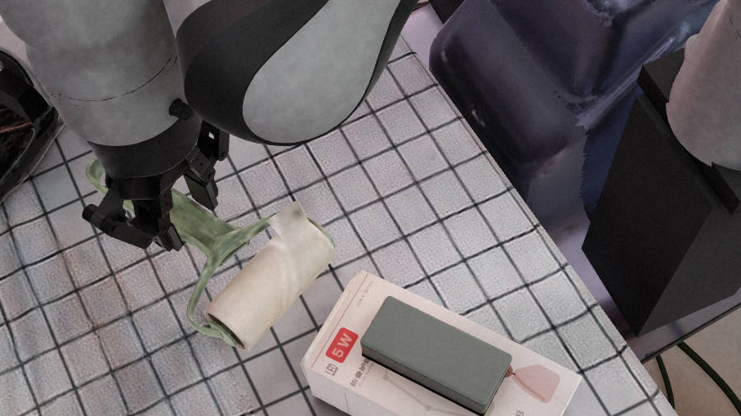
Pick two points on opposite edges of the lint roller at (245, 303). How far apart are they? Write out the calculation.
Real size ≈ 10.1 cm
Edges: (241, 349), (253, 222)
Size in the image = √((253 - 241)² + (349 - 222)²) = 128 px
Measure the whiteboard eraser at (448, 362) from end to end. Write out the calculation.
Real size ≈ 11.2 cm
Edges: (370, 323), (499, 387)
Size in the image = √((499 - 370)² + (387 - 323)²) = 144 px
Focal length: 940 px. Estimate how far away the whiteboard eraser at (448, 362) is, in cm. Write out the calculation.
Distance = focal length · real size / size in the image = 940 · 11.2 / 144 = 73.1 cm
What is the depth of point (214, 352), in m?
0.866
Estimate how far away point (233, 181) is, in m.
0.937
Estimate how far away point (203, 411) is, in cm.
84.5
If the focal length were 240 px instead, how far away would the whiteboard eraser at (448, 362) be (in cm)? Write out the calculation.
Distance = focal length · real size / size in the image = 240 · 11.2 / 144 = 18.7 cm
